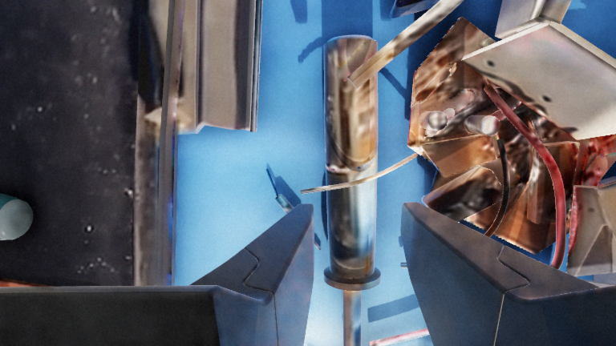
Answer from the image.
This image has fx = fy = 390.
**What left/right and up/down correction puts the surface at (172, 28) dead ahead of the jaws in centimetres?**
Left by 6.1 cm and up by 5.1 cm.

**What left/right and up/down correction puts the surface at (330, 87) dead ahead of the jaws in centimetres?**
Left by 0.8 cm and up by 3.4 cm.

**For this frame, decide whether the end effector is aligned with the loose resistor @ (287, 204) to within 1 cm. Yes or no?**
No.

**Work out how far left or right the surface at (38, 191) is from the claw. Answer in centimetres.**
Left by 11.2 cm.

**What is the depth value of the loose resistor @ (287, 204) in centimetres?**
Approx. 13.8 cm.

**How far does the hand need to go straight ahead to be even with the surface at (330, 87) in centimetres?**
Approx. 2.4 cm.

